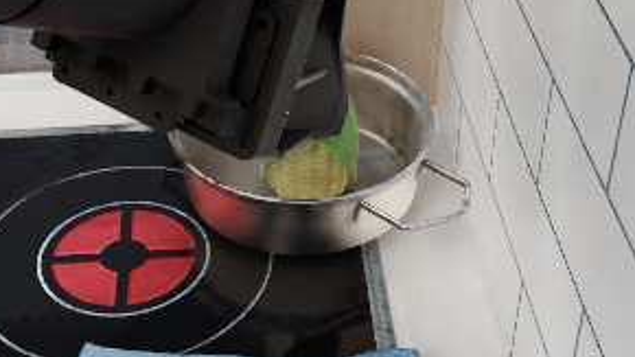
Input: For my depth test, please say which of the surface at (622, 344) and the surface at (325, 334) is the farther object.
Output: The surface at (325, 334)
Input: Need to know how much deeper the surface at (360, 204) is than the surface at (257, 22).
Output: Around 6.9 cm
Input: From where this photo was taken, how far away is the surface at (77, 252)?
Output: Around 41.3 cm
Input: How much distance separates the camera from the surface at (509, 248)?
Output: Around 37.3 cm
Input: How far does the surface at (246, 314) lie from the point of view of this shot?
Output: Around 38.9 cm
Input: Estimate how far the surface at (257, 22) lies from the surface at (77, 252) in the physical scene.
Output: Around 13.2 cm
